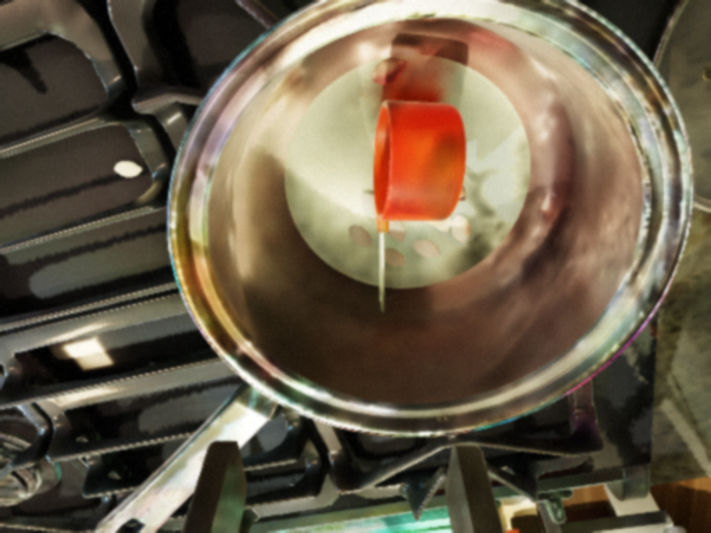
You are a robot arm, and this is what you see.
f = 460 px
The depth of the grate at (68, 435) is 0.390 m.
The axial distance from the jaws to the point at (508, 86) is 0.146 m.
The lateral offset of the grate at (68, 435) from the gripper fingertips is 0.240 m to the left.
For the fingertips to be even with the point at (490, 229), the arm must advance 0.147 m.
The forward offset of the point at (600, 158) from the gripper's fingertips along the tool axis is 0.106 m.
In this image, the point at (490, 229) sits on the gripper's right.
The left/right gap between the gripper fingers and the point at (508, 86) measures 0.072 m to the right.
